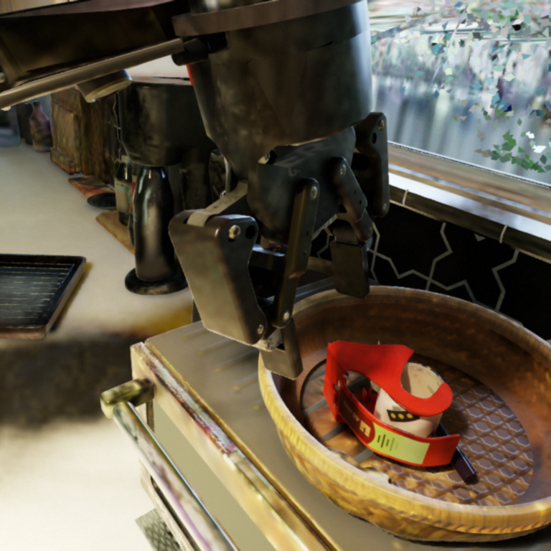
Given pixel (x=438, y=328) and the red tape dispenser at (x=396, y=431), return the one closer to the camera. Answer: red tape dispenser at (x=396, y=431)
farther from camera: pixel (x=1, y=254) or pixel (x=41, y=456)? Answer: pixel (x=1, y=254)
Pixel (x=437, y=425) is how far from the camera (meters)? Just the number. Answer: 0.327
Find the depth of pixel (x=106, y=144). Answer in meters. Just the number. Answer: 1.583
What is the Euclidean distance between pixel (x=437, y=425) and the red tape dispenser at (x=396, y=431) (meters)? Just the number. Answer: 0.038
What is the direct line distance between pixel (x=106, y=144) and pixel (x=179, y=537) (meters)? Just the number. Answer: 1.393
